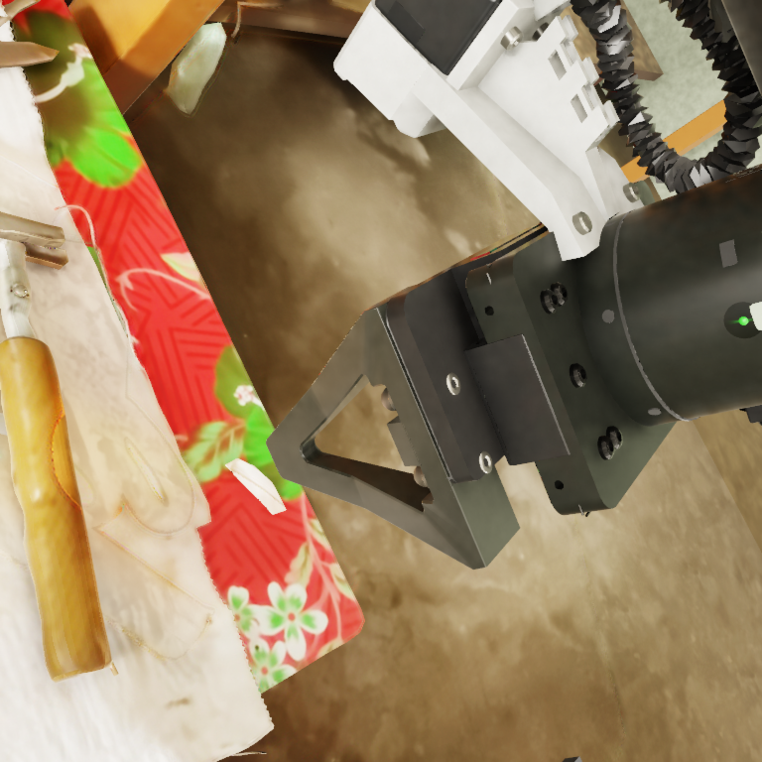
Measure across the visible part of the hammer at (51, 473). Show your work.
Physical span ~ 21.7 cm
Opposite edges: (20, 217), (76, 677)
Apparent span = sqrt((76 - 20)**2 + (677 - 217)**2) = 463 px
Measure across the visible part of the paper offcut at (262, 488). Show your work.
Physical span ~ 4.0 cm
Opposite edges: (234, 459), (283, 510)
Apparent span = sqrt((283 - 234)**2 + (510 - 459)**2) = 71 px
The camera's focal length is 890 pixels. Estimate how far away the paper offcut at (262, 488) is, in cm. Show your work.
Depth = focal length * physical span / apparent span = 890 * 4.0 / 71 = 50.1 cm
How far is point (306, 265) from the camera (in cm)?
109.8
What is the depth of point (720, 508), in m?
1.577
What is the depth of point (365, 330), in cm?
20.8
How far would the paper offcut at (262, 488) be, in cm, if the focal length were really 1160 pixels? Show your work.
Depth = focal length * physical span / apparent span = 1160 * 4.0 / 71 = 65.4 cm
